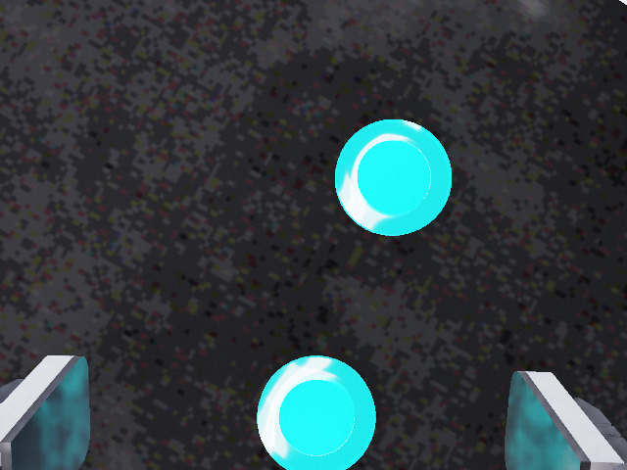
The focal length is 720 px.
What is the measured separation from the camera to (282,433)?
0.171 meters

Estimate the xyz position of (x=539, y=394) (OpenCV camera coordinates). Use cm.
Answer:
(4.1, 2.9, 13.0)

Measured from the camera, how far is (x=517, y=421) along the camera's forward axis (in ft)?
0.457

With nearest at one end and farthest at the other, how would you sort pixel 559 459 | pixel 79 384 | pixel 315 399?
pixel 559 459 → pixel 79 384 → pixel 315 399

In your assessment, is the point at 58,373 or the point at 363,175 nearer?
the point at 58,373

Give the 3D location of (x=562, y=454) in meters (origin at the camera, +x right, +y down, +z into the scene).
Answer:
(0.040, 0.035, 0.115)

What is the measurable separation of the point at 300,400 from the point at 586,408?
66 millimetres

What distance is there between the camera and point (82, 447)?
14.2cm

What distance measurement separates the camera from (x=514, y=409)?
141mm

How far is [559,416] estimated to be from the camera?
0.122 metres

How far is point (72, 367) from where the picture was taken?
0.442ft

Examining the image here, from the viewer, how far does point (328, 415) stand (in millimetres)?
171

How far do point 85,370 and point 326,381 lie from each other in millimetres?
57

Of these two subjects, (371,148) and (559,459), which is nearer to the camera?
(559,459)

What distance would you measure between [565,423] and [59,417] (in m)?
0.088

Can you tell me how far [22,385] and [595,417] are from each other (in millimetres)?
103

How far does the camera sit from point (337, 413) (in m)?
0.171

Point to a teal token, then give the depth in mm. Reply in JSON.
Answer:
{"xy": [319, 413], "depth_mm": 171}
